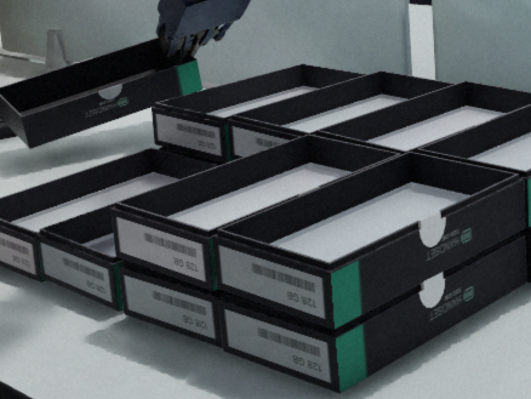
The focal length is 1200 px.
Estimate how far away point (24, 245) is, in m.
0.95
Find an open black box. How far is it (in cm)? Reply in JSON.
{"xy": [369, 262], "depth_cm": 73.3}
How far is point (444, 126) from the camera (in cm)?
107.8
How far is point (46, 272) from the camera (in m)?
0.94
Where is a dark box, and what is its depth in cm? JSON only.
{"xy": [141, 83], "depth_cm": 129.8}
